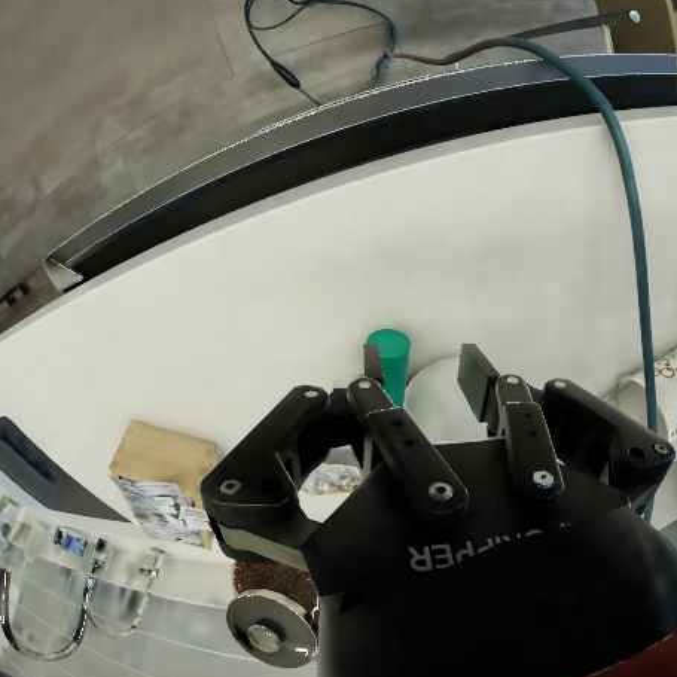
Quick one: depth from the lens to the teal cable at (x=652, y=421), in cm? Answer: ~18.2 centimetres
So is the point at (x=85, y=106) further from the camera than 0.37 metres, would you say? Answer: yes
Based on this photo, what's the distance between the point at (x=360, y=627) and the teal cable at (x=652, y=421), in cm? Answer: ~26.2 centimetres
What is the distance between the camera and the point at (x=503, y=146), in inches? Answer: ~6.1 inches
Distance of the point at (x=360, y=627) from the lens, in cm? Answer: ~4.2 centimetres
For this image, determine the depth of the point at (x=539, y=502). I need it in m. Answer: ~0.066 metres
